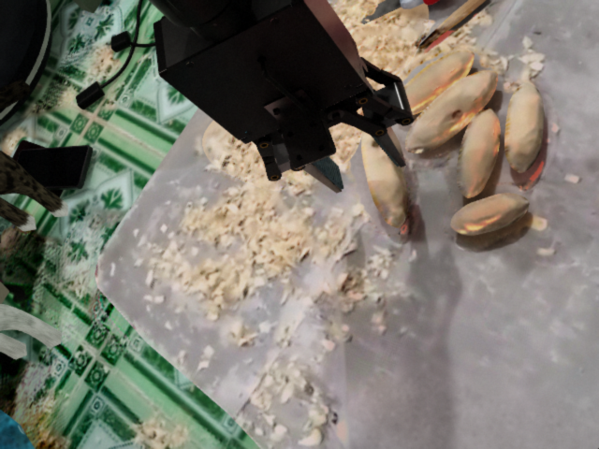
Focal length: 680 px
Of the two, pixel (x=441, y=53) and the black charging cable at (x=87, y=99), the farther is the black charging cable at (x=87, y=99).
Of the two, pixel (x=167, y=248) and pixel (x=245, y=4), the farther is pixel (x=167, y=248).
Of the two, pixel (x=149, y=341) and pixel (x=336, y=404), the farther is pixel (x=149, y=341).
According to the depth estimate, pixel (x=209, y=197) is 69 cm from the camera.
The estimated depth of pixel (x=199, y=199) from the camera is 69 cm.
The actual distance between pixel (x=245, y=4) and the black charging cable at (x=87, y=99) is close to 98 cm.
